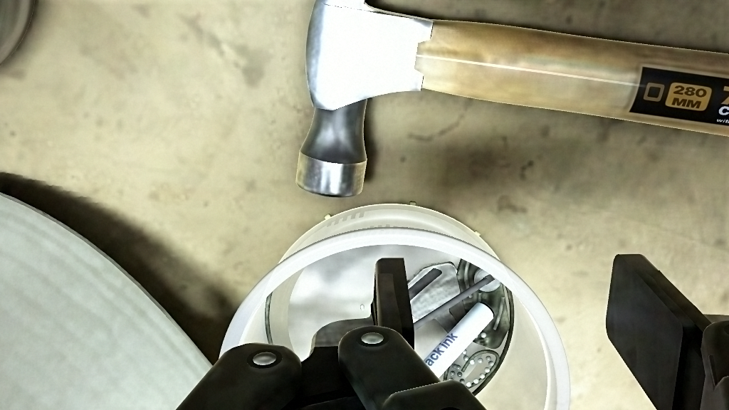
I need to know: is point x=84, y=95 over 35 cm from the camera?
No
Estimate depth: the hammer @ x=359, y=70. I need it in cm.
22.4 cm
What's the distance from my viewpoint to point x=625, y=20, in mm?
240 mm
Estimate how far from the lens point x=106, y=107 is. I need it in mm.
251 mm
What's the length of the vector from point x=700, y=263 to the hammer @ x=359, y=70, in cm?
15.6 cm
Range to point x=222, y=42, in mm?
243 mm
